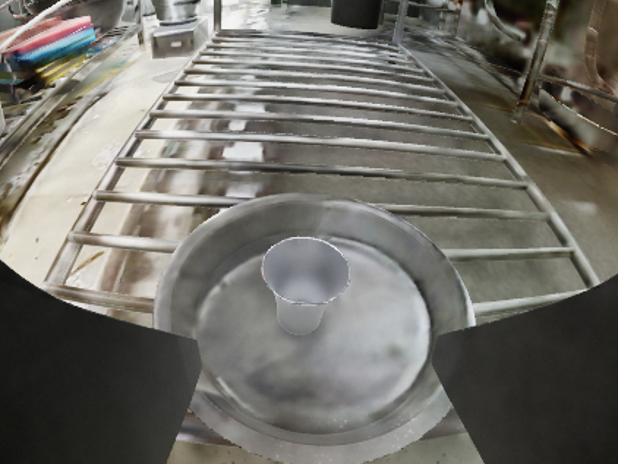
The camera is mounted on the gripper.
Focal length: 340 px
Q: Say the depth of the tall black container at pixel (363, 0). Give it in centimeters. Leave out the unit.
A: 156.1
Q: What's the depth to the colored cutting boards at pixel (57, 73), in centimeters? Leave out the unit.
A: 63.7
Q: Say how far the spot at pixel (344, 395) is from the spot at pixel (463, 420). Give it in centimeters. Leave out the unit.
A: 18.2
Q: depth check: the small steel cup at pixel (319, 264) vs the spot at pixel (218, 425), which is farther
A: small steel cup at pixel (319, 264)
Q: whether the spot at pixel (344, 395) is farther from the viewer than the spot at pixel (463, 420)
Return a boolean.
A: true
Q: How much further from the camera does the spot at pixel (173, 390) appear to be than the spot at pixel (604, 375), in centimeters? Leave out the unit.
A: 3.8
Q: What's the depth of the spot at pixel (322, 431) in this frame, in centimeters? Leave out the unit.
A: 21.8
